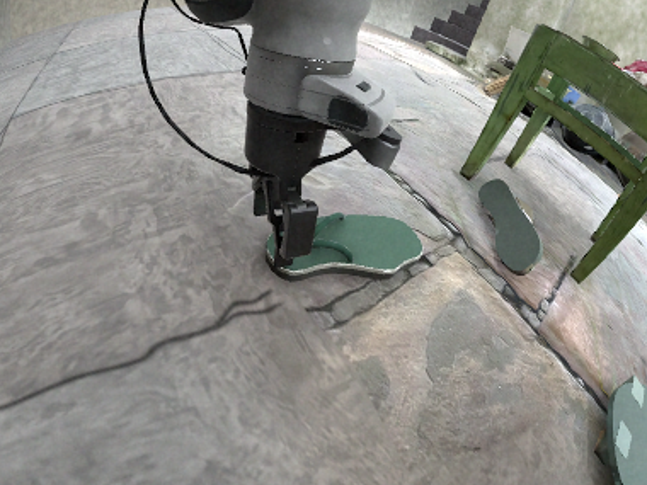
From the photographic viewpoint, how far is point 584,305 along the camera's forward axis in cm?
48.8

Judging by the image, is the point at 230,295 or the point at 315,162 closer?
the point at 315,162

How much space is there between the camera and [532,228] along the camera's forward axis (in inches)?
19.27

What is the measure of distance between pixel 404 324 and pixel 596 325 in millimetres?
458

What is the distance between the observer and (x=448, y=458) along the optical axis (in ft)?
0.896

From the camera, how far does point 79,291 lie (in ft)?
1.051

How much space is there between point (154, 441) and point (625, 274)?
1.130m

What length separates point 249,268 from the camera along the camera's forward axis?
40.9 centimetres

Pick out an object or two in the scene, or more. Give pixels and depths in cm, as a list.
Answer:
- green oval board [625,446]: 23.0 cm
- grey sandal [503,208]: 56.5 cm

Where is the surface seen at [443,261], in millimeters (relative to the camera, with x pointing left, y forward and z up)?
(-198, 493, -31)

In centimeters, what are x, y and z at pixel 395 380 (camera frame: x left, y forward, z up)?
(-8.2, 33.7, -16.2)

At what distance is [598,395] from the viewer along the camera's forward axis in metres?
0.340

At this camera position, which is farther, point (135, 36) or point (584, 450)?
point (135, 36)

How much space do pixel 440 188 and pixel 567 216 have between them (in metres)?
0.487

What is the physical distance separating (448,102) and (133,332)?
4.471ft

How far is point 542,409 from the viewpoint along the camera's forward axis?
0.323m

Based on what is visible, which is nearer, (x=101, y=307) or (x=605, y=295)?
(x=101, y=307)

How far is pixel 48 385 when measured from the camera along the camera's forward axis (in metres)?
0.232
